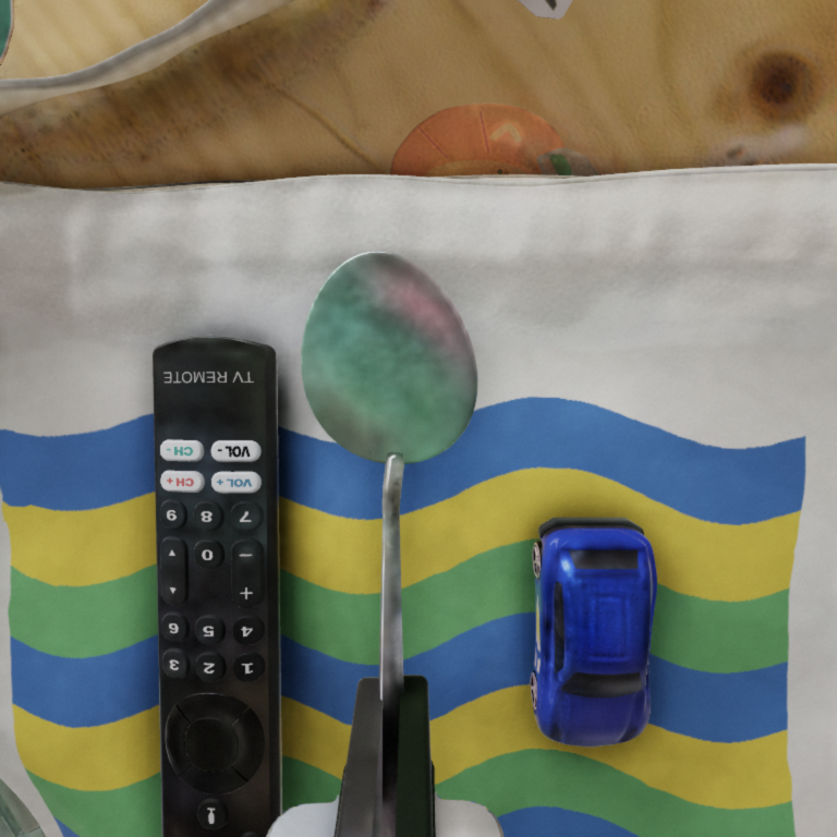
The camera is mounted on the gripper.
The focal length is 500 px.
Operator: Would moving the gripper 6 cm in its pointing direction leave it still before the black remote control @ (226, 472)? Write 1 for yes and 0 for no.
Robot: 0
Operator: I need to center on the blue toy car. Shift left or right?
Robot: right
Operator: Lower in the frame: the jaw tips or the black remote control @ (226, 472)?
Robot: The jaw tips are lower in the frame.
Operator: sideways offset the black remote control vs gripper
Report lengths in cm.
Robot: 4.9 cm to the left to line up with the black remote control.
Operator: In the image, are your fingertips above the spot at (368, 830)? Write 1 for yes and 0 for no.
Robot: 1.
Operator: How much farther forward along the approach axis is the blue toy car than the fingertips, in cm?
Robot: 1.9 cm ahead.
